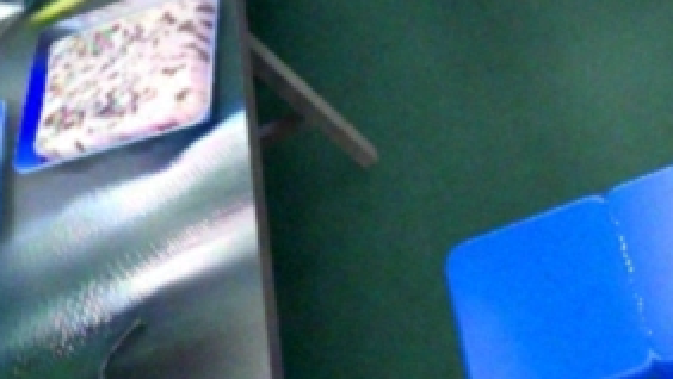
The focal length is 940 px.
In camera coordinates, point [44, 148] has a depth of 1.51 m.
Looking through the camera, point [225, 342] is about 1.23 m away.
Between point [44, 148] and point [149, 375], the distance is 0.44 m.
